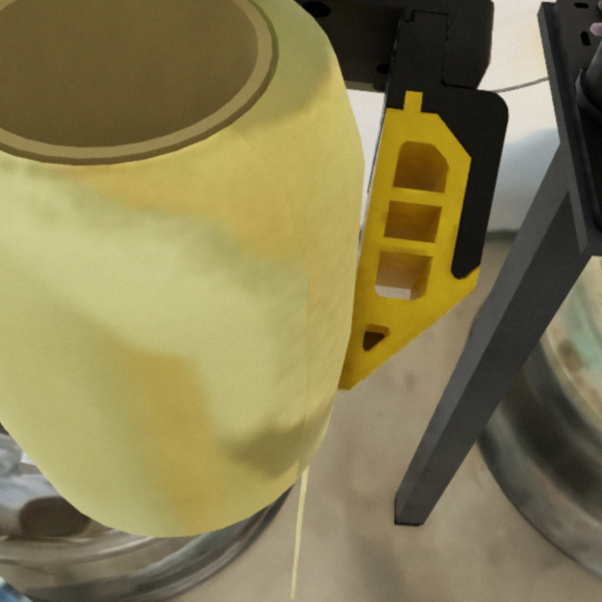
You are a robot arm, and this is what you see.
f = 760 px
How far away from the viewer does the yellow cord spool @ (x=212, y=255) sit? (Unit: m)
It's 0.097 m away.

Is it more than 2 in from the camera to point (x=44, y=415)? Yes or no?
Yes.

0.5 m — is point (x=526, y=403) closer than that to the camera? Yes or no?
No.

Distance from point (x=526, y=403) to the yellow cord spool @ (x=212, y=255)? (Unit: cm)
Around 111.8 cm.

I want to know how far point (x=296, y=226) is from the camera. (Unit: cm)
Maybe 10.4 cm.

